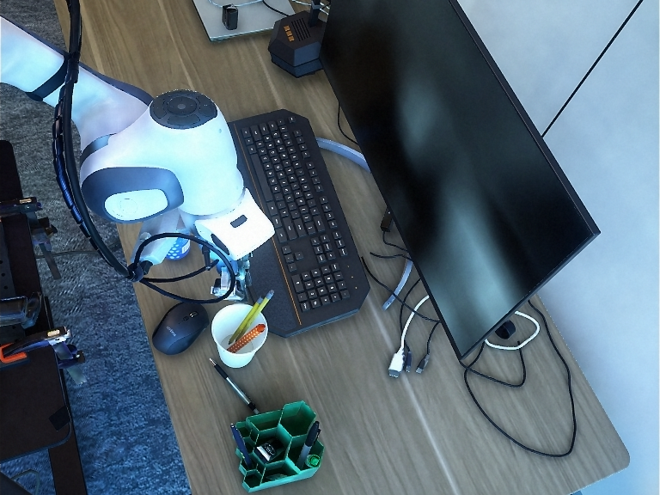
How far is the black monitor at (x=483, y=216) from me, looking through this camera (m)?
0.907
Next: the black computer mouse at (x=188, y=318) or the point at (x=442, y=65), which is closer to the camera?
point at (x=442, y=65)
Tell me if the small block at (x=266, y=449) is nearer to the camera than 0.7 m.
No
what depth is the orange polka-dot marker at (x=257, y=330) at
Report lengths in m.
1.018
How far from the point at (x=455, y=291) is the black monitor at (x=483, y=216) (m)?
0.166
please estimate depth for the pen at (x=233, y=384)
Report lengths in m.
1.069
